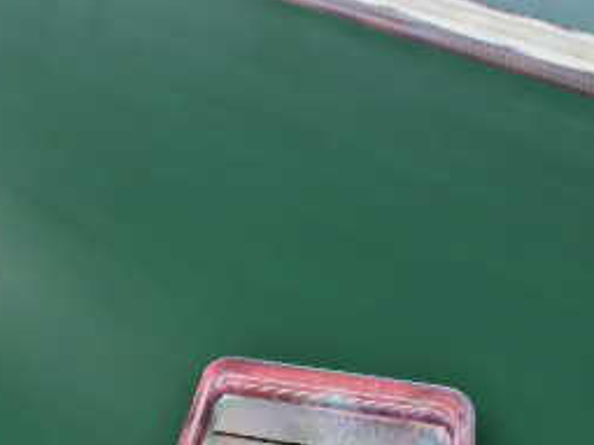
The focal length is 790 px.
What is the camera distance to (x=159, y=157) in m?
0.275

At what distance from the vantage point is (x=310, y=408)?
0.587 feet

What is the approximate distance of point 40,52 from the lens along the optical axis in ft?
1.099

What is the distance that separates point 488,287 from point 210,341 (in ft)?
0.261

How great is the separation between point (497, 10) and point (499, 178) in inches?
4.86

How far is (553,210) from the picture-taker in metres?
0.251

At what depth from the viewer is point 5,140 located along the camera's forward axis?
0.927 ft

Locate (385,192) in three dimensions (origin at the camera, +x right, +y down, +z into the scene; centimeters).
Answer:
(2.9, -1.0, 25.9)

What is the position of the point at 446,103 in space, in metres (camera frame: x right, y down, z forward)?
(0.057, -0.045, 0.302)

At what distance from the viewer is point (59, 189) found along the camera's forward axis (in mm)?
260

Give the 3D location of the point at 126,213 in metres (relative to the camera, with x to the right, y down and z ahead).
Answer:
(-0.054, -0.003, 0.250)

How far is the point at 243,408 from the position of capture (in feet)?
0.587

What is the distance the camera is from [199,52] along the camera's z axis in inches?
13.19

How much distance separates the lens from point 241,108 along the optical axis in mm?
300
